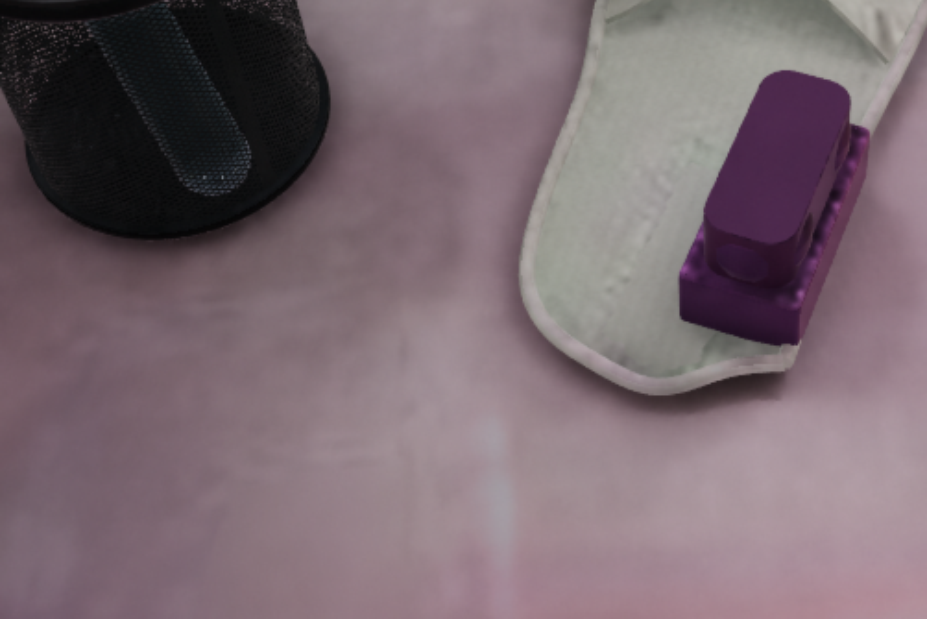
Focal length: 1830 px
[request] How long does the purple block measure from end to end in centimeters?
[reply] ~7.0 cm
